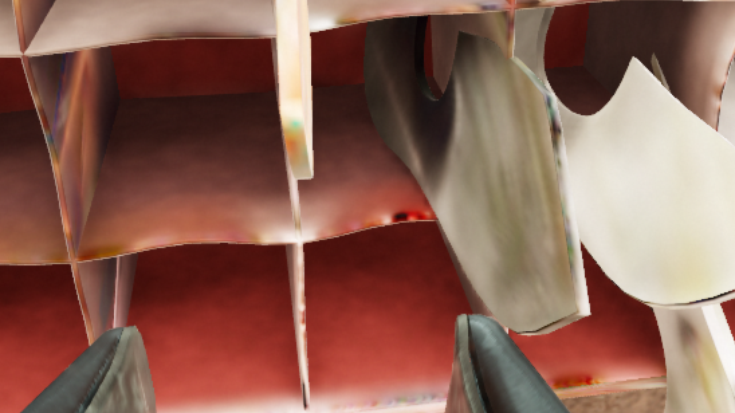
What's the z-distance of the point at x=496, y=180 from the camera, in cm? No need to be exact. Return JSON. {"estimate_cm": 22}
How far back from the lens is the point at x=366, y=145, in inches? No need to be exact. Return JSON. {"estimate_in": 11}
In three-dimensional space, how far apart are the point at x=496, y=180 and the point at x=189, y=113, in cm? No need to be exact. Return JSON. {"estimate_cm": 13}
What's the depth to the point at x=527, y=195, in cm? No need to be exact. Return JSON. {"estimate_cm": 21}
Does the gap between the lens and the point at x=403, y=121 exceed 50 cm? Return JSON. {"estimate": false}
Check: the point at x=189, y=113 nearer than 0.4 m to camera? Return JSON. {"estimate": true}
